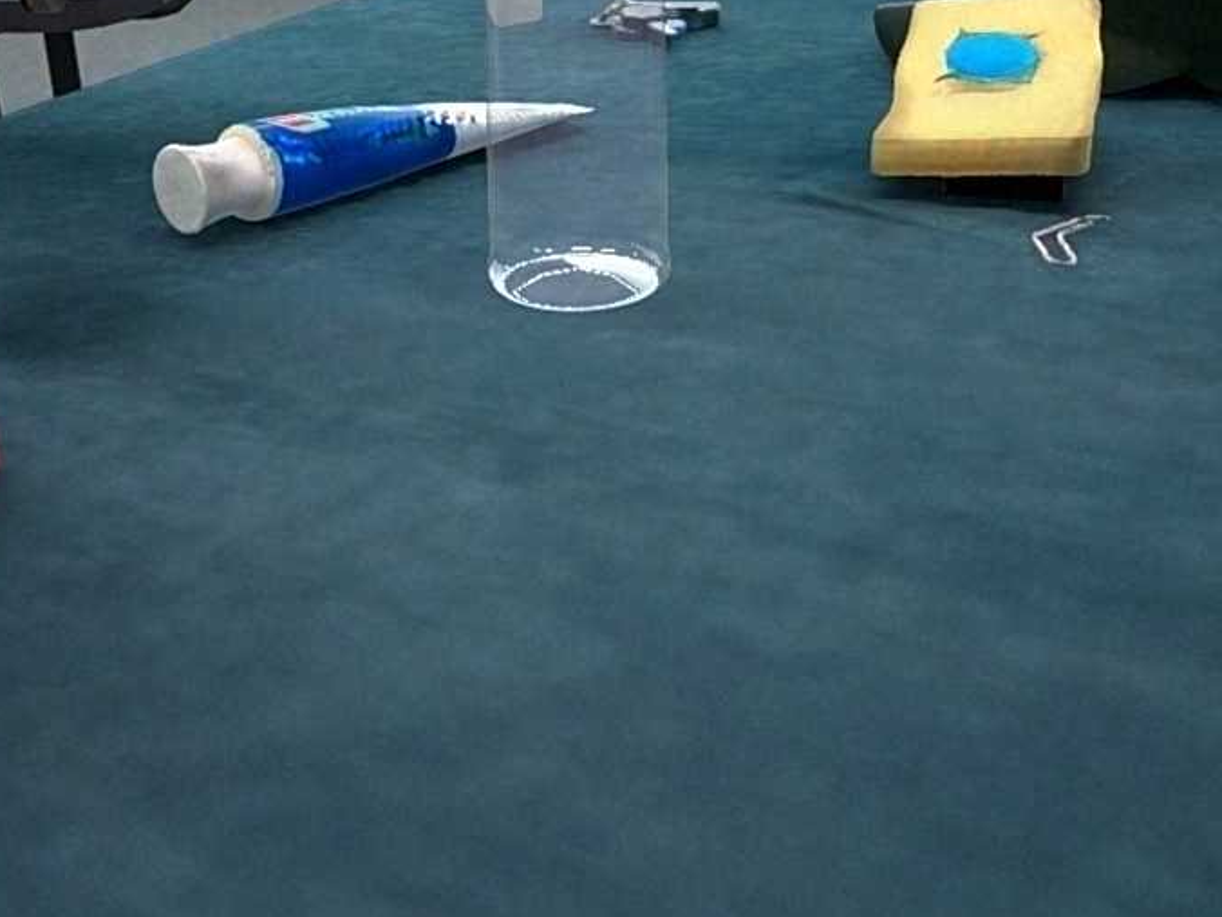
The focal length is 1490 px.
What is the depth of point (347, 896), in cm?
23.5
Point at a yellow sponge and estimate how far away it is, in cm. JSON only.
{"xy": [969, 84], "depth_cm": 55.3}
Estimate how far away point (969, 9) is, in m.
0.59
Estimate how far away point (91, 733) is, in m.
0.28
